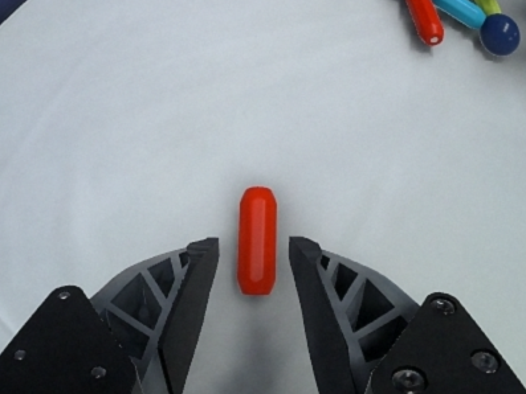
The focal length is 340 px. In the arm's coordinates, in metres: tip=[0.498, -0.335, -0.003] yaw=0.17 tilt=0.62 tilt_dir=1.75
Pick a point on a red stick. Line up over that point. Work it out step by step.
Red stick: pixel (257, 239)
Going straight down, the gripper lands at: (255, 264)
Error right in the image ≈ 0.001 m
Error up in the image ≈ 0.011 m
Image right, in the arm's axes = (cos(yaw), sin(yaw)) = (cos(0.17), sin(0.17)) = (0.986, 0.169)
Image up, in the arm's axes = (-sin(yaw), cos(yaw)) = (-0.169, 0.986)
Move = error right × image right + error up × image up = 0.001 × (0.986, 0.169) + 0.011 × (-0.169, 0.986) = (-0.001, 0.011) m
Goal = tip + move = (0.498, -0.335) + (-0.001, 0.011) = (0.497, -0.324) m
Distance to move = √((-0.001)² + 0.011²) = 0.011 m
Lined up before the move (within 0.02 m)? 0.011 < 0.02, so yes
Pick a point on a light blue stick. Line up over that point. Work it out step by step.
Light blue stick: pixel (476, 16)
Going straight down, the gripper lands at: (255, 264)
Error right in the image ≈ 0.162 m
Error up in the image ≈ 0.172 m
Image right, in the arm's axes = (cos(yaw), sin(yaw)) = (cos(0.17), sin(0.17)) = (0.986, 0.169)
Image up, in the arm's axes = (-sin(yaw), cos(yaw)) = (-0.169, 0.986)
Move = error right × image right + error up × image up = 0.162 × (0.986, 0.169) + 0.172 × (-0.169, 0.986) = (0.131, 0.197) m
Goal = tip + move = (0.498, -0.335) + (0.131, 0.197) = (0.629, -0.138) m
Distance to move = √(0.131² + 0.197²) = 0.237 m
Lined up before the move (within 0.02 m)? 0.237 ≥ 0.02, so no
